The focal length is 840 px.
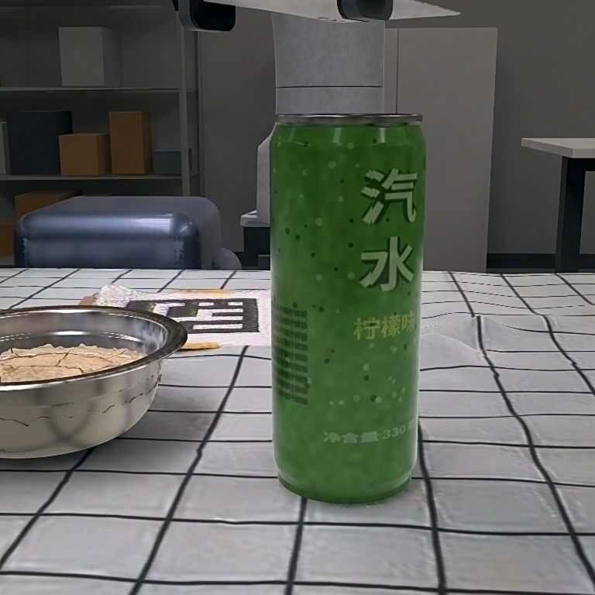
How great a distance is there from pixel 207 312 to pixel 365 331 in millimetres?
300

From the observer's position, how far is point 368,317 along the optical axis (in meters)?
0.287

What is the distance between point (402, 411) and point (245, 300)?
32.1 centimetres

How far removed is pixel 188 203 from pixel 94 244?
0.140 meters

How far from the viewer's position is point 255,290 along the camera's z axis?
0.637 metres

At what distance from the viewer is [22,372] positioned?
0.383 meters

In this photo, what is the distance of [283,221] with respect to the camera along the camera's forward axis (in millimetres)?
291

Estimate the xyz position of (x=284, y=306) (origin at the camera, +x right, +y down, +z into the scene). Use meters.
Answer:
(-0.005, 0.003, 0.297)

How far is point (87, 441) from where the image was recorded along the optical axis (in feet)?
1.138

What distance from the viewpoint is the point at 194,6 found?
0.899 feet

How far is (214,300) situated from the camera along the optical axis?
610mm

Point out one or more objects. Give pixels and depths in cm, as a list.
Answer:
- green drink can (353,394): 29.3 cm

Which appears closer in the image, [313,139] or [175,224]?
[313,139]

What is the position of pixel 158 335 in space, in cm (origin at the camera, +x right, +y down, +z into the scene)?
(-6.7, 1.8, 40.3)

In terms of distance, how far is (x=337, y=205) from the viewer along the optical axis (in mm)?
278

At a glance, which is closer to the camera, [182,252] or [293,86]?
[293,86]

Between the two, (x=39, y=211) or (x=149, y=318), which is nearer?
(x=149, y=318)

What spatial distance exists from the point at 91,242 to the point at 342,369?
66.0 cm
